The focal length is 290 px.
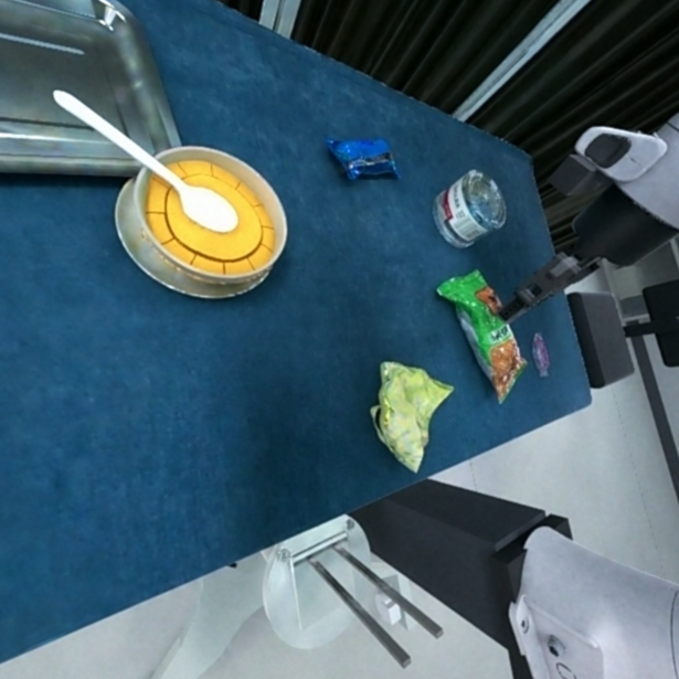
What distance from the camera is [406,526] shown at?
564 mm

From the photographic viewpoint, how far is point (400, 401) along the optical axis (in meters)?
0.328

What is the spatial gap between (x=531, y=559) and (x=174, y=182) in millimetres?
596

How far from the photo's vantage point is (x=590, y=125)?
62.9cm

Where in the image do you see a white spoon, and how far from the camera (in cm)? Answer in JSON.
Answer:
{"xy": [212, 209], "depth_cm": 25.8}

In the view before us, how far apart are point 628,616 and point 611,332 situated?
4.879ft

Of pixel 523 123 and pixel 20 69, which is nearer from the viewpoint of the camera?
pixel 20 69

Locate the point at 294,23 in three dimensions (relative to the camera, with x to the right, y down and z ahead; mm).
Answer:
(-74, -519, 492)

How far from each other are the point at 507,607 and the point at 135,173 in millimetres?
647

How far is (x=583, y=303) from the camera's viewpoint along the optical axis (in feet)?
4.231

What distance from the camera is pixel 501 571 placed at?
0.384m

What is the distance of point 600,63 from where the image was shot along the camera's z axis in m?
0.561

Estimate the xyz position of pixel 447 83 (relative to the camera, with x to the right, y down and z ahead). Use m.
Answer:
(0.238, -0.560, 0.649)

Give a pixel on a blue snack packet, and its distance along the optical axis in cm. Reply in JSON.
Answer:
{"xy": [353, 156], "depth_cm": 38.1}

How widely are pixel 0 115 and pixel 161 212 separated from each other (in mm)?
140

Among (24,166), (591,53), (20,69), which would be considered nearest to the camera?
(24,166)

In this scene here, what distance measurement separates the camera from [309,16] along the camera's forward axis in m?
0.486

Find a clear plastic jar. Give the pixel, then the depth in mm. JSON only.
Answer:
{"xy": [458, 215], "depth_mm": 448}

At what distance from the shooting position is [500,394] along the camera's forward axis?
0.426m

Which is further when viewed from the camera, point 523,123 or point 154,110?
point 523,123

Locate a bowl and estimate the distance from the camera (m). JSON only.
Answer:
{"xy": [269, 202], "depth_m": 0.286}

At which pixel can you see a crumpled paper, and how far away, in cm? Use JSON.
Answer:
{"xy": [406, 400], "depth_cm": 34.4}
